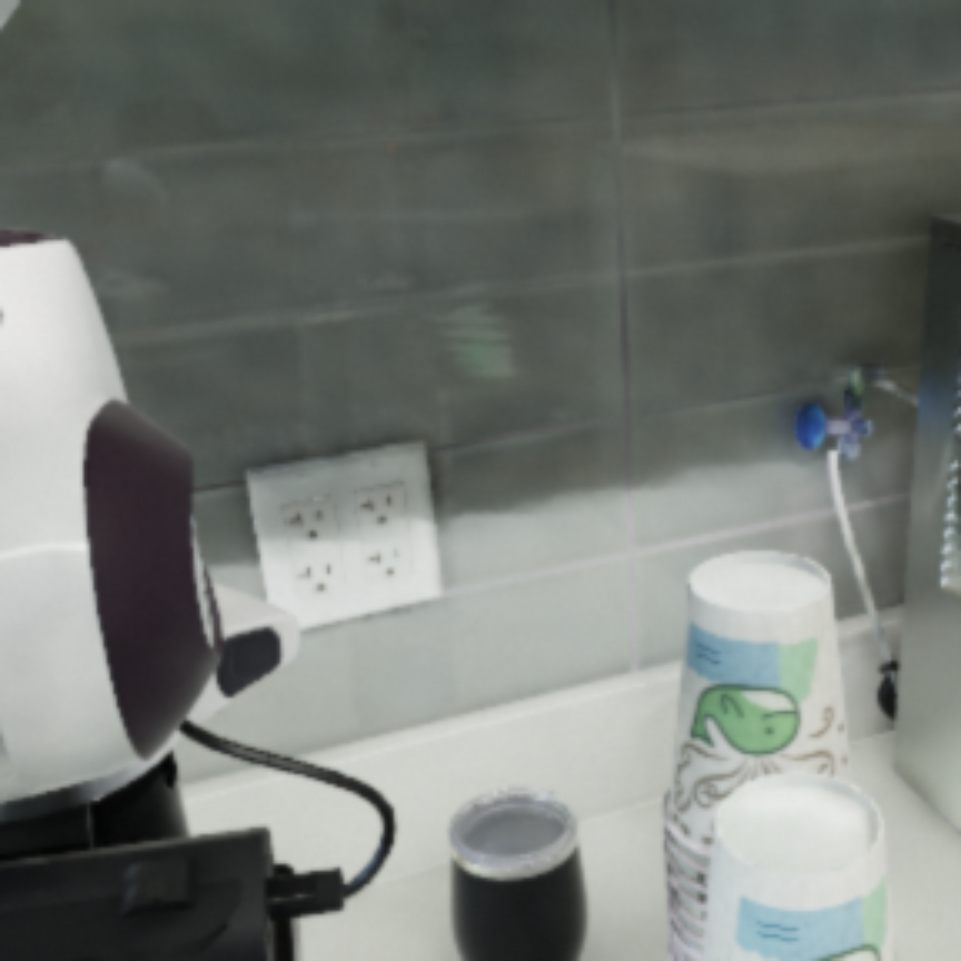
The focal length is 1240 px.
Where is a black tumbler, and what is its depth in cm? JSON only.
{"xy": [498, 919], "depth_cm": 73.3}
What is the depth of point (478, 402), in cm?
82.5
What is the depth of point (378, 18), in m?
0.724
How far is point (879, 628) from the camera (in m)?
0.972
